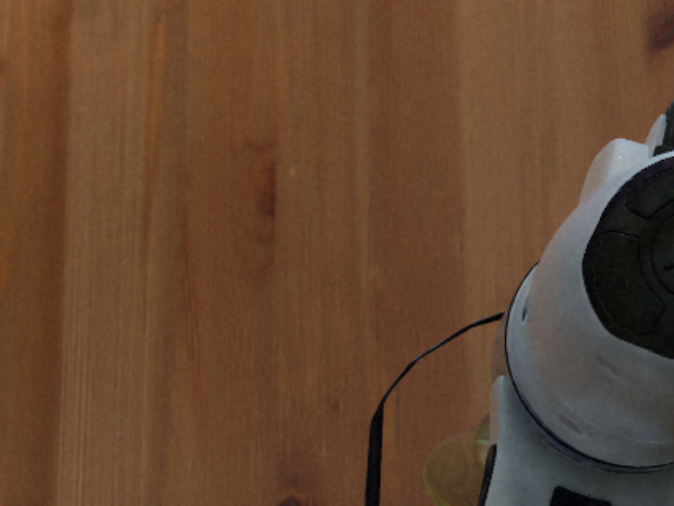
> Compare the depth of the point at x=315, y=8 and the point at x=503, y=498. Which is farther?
Probably the point at x=315, y=8.
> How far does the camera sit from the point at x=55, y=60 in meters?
The camera is 1.70 m from the point at x=55, y=60.
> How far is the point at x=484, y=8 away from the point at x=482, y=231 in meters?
About 0.13 m.
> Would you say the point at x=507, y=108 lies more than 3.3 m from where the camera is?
no
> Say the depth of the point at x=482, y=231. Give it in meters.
The camera is 1.63 m from the point at x=482, y=231.
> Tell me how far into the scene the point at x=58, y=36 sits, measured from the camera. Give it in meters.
1.71 m from the camera.
